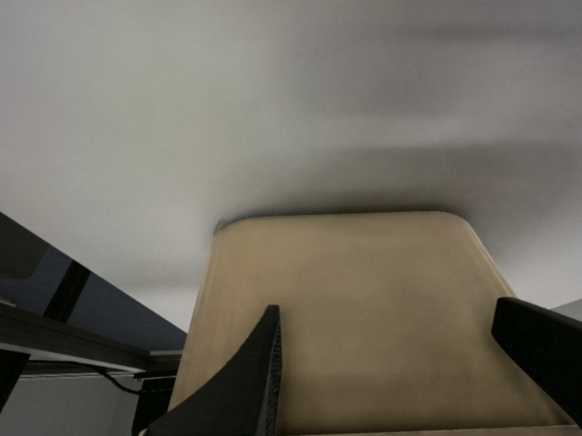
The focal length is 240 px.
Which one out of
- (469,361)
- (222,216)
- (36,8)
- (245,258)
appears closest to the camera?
(36,8)

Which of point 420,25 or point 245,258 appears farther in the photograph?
point 245,258

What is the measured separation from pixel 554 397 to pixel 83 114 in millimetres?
229

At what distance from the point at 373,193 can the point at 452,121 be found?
60 mm

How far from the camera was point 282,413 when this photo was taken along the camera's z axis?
106 mm

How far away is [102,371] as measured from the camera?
0.512 meters

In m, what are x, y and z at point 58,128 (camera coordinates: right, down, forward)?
(-0.116, -0.045, 0.121)

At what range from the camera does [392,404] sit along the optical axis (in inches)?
4.25

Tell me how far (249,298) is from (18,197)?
167 millimetres

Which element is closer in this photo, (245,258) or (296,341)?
(296,341)

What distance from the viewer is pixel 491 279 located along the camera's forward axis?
5.88 inches

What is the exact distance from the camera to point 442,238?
6.45 inches

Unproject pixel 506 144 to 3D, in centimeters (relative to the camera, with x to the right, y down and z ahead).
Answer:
(12.2, -4.2, 13.9)

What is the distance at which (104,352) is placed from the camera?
0.395m

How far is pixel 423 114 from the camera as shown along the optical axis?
122 mm

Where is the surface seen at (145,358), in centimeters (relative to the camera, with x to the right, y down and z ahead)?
(-31.2, 30.1, 52.3)

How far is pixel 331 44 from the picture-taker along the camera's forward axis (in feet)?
0.316

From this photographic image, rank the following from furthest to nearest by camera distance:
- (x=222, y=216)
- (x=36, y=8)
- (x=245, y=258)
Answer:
(x=222, y=216), (x=245, y=258), (x=36, y=8)

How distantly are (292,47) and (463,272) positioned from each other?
0.500ft

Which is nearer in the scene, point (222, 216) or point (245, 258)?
point (245, 258)

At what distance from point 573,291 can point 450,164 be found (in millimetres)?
405

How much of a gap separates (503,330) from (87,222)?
0.869ft

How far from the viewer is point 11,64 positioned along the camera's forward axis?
9.8 centimetres
